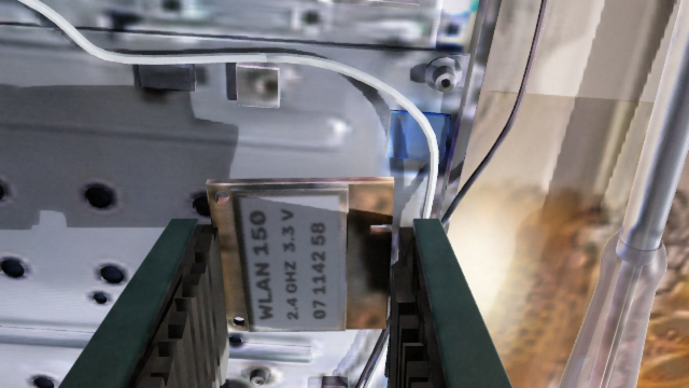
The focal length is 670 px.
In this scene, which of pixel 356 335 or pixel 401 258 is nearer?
pixel 401 258

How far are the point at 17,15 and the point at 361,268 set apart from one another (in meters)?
0.070

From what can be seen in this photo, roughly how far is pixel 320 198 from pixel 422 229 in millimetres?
16

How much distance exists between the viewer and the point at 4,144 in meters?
0.123

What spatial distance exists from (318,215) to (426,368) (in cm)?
3.2

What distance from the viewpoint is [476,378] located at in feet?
0.220

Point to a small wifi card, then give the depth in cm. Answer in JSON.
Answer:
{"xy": [301, 268], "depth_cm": 10.3}

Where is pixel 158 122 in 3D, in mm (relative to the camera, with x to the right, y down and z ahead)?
(-33, -13, 120)

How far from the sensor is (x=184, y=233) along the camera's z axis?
96 mm

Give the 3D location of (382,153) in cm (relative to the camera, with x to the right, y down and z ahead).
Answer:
(0.7, -0.7, 12.4)

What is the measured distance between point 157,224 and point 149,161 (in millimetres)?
15

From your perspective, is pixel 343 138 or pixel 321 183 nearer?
pixel 321 183

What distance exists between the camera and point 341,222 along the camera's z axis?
9.7 centimetres

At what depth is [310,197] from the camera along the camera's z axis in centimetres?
9.4

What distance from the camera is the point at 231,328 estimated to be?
0.113m

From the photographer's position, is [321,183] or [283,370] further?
[283,370]

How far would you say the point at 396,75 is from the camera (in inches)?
4.53

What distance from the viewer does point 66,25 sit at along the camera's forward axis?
0.107 m
